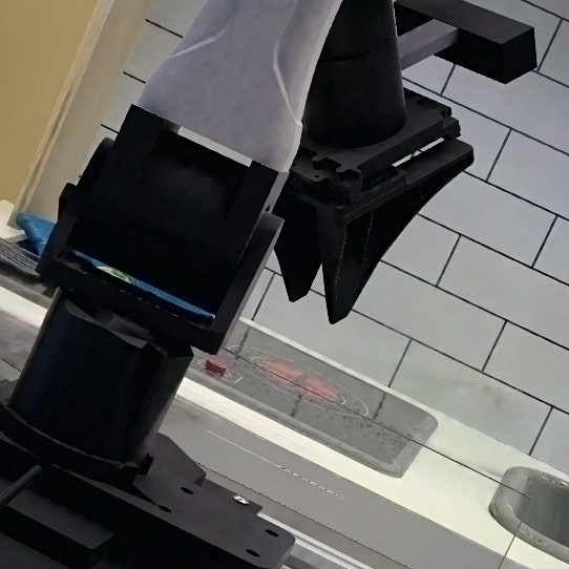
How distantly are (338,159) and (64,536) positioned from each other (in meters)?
0.406

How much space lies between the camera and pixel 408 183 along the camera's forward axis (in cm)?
125.3

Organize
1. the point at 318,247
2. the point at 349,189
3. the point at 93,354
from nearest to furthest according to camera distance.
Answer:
the point at 93,354
the point at 349,189
the point at 318,247

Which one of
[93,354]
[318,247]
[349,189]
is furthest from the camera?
[318,247]

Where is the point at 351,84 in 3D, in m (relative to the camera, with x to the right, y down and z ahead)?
(0.036, -0.107, 1.224)

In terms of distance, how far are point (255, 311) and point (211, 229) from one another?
560mm

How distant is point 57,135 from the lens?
1.424 m

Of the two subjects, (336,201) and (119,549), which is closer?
(119,549)

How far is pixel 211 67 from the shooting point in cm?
92.3

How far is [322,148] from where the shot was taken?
1250mm

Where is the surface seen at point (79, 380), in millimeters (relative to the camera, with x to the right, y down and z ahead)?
(-82, 38, 917)

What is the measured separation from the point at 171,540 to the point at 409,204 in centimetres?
41.0

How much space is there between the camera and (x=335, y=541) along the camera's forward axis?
1.209 meters

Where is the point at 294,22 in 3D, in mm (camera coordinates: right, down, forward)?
(4, -105, 921)

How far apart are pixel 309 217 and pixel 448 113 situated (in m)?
0.099

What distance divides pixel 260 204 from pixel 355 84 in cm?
31.6

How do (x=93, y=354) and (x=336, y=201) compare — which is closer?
(x=93, y=354)

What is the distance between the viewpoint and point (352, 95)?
1228 millimetres

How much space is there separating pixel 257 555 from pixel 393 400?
0.499m

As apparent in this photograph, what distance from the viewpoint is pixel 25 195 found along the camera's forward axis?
1431mm

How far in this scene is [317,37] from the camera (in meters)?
0.926

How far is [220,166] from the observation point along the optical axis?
0.937m

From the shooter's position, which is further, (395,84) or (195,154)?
(395,84)
